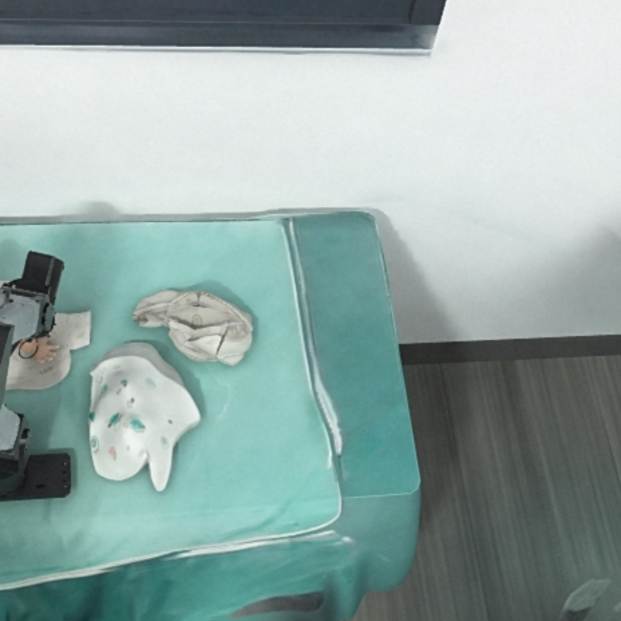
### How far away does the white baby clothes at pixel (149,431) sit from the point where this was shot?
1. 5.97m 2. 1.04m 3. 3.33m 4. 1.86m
4.

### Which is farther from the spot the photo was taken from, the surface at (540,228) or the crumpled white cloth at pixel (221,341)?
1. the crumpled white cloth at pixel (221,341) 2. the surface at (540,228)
2.

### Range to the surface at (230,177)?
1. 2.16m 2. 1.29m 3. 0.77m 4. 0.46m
1.

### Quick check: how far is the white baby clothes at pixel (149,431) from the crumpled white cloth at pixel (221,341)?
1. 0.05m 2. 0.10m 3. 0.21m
3.

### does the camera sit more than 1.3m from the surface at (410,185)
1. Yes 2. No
1.

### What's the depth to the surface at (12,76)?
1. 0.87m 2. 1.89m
2.

